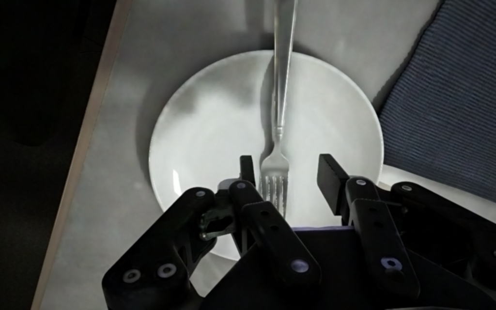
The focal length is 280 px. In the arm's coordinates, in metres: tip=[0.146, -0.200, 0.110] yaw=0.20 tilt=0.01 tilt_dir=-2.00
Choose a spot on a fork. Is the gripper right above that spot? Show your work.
Fork: at (287, 24)
Going straight down, the gripper lands at: (271, 133)
Offset right in the picture ≈ 0.005 m
Offset up in the picture ≈ 0.085 m
Picture right, in the arm's axes = (cos(yaw), sin(yaw)) = (cos(0.20), sin(0.20)) = (0.980, 0.199)
Picture up, in the arm's axes = (-sin(yaw), cos(yaw)) = (-0.199, 0.980)
Move = offset right · picture right + offset up · picture up = 0.005 · (0.980, 0.199) + 0.085 · (-0.199, 0.980) = (-0.012, 0.084) m
New position = tip + move = (0.146, -0.200) + (-0.012, 0.084) = (0.134, -0.116) m
Length of the move = √((-0.012)² + 0.084²) = 0.085 m
Lined up (within 0.02 m)? 0.085 ≥ 0.02, so no
